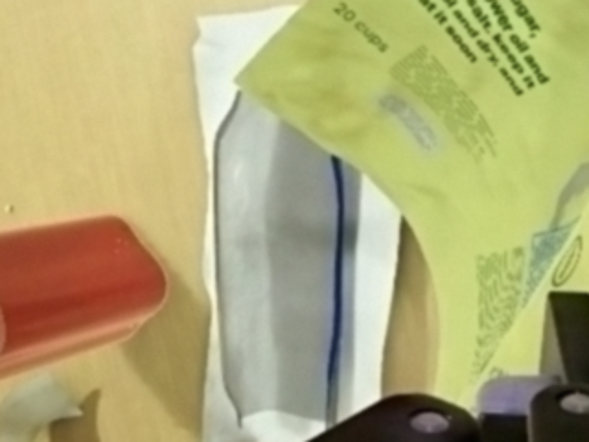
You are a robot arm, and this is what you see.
**What's the length of the vector from pixel (208, 264) to the yellow green snack bag located at (543, 37)? Give it in metres.**
0.368

**Which is closer: the yellow green snack bag located at (543, 37), pixel (111, 415)?**
yellow green snack bag located at (543, 37)

**Which of pixel (507, 124) and pixel (208, 264) is the camera farther from?**
pixel (208, 264)

**What depth does the camera see pixel (400, 201) at? Give it in metres.**
0.472

**From pixel (273, 85), how far is pixel (389, 231)? Give it in metres.**
0.142

**does pixel (389, 231) sit further than 1m away from the lens
True or false?**
false

**I'd like the distance from the camera to pixel (273, 85). Give it in metres.**
0.446

